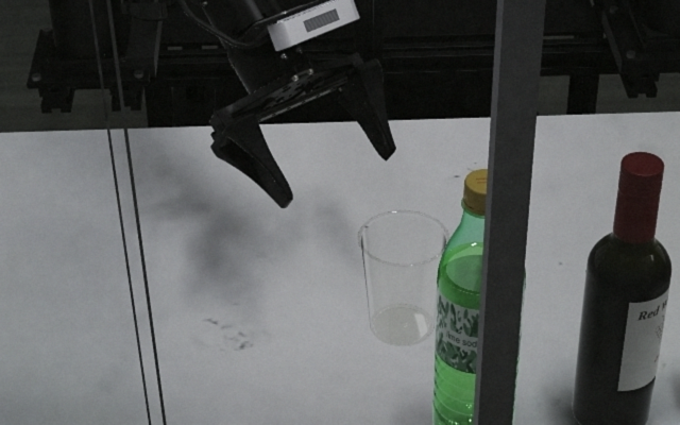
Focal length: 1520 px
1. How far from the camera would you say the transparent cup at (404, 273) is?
1.19 meters
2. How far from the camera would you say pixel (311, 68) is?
1.23 meters
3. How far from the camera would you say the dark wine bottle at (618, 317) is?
1.08 meters
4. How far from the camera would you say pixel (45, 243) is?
1.36 meters
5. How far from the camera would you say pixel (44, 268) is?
1.33 meters
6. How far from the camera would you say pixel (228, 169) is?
1.45 meters
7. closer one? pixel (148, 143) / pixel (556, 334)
Pixel (556, 334)
